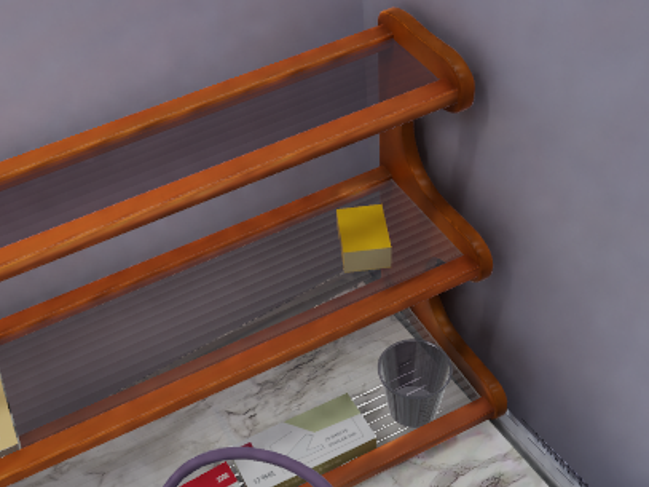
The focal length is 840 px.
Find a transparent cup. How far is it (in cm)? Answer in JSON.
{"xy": [401, 363], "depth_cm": 71.1}
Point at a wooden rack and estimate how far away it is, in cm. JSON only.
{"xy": [88, 399], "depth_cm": 59.0}
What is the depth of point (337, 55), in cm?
60.2
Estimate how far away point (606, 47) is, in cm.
46.0
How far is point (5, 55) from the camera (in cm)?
54.2
